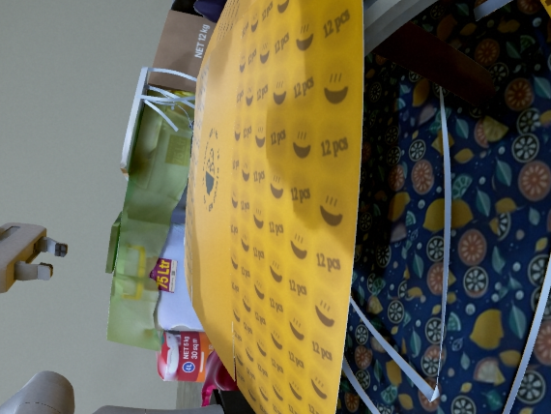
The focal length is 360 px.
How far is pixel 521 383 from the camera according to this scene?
0.782ft

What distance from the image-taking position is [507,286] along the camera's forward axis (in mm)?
285

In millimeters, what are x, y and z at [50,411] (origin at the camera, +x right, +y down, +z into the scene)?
(-370, 340, 437)

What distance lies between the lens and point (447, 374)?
32.4cm

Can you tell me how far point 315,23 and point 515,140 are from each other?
26.5cm

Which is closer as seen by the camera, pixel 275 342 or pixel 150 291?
pixel 275 342

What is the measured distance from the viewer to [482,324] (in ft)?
0.990

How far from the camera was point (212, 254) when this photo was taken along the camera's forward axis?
40.6cm

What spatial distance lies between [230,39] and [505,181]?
315 mm

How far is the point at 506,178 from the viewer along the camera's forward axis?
1.021 ft

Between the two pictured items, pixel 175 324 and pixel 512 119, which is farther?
pixel 175 324

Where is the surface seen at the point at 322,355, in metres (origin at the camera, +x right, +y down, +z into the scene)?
(0.029, 0.088, 0.198)

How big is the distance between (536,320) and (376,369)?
0.819 feet

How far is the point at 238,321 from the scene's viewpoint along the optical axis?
34.0 cm

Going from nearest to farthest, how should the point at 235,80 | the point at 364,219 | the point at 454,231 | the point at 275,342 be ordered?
the point at 275,342
the point at 235,80
the point at 454,231
the point at 364,219

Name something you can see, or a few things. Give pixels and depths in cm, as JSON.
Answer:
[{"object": "dark wooden stool", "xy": [453, 73], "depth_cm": 31.1}, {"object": "yellow box sheet", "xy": [288, 253], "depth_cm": 22.0}, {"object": "white strip", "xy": [543, 293], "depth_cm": 24.2}]

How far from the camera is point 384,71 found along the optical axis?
546mm
